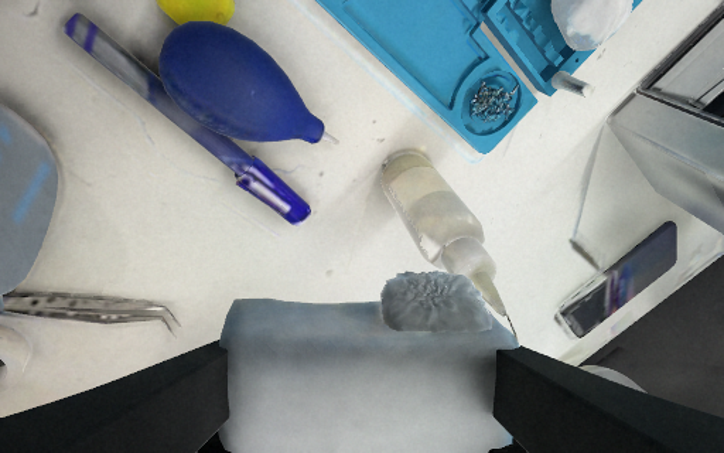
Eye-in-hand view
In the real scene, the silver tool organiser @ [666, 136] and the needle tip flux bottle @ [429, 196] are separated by 15.3 cm, point to point.
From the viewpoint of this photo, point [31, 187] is 18.8 cm away.
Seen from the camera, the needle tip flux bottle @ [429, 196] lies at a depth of 21.3 cm.
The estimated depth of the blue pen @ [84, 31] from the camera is 16.1 cm.
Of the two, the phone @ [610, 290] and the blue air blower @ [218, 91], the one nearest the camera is the blue air blower.
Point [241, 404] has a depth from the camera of 5.6 cm.
